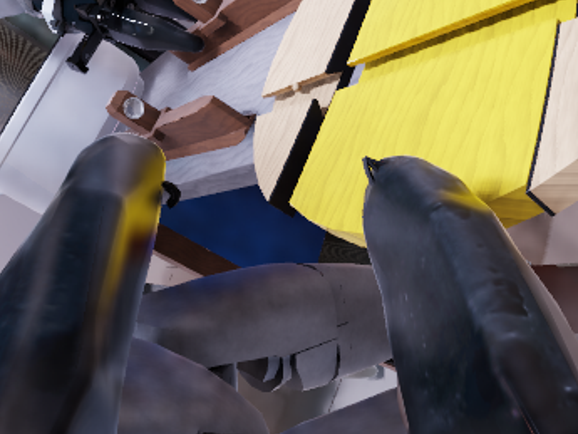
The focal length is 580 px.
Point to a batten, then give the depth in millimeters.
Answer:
[223,131], 276 millimeters

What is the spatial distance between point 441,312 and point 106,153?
52mm

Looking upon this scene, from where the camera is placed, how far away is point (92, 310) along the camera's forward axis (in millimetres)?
58

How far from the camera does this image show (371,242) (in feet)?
0.320

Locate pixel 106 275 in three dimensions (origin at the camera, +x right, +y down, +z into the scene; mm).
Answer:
(-20, 7, 63)

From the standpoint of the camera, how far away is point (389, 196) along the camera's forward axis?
0.092 meters

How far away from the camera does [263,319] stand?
0.407 metres

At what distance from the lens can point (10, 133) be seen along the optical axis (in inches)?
17.93

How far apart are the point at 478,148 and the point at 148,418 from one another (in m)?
0.175

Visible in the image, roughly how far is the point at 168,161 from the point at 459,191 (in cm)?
29.4

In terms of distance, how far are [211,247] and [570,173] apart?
605 millimetres

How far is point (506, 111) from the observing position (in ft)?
0.396

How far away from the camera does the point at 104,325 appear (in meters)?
0.060

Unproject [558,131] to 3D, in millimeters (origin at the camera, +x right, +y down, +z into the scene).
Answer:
(53, -15, 106)

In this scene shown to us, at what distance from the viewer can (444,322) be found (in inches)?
2.75
